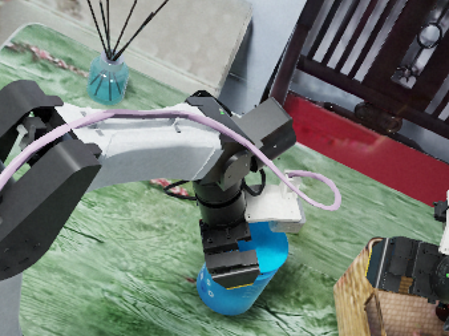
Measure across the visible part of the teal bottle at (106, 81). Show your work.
Physical size ≈ 6.7 cm
Endpoints: (87, 77), (126, 85)
Apparent size = √((126 − 87)² + (85 − 77)²) = 40 px
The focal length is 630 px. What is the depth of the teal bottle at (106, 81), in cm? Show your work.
Distance from the camera = focal length × physical size ÷ apparent size = 630 × 6.7 ÷ 40 = 105.5 cm
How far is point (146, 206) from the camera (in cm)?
102.1
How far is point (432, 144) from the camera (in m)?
1.919
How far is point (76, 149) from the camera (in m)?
0.439
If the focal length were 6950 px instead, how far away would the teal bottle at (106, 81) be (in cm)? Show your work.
Distance from the camera = focal length × physical size ÷ apparent size = 6950 × 6.7 ÷ 40 = 1164.1 cm
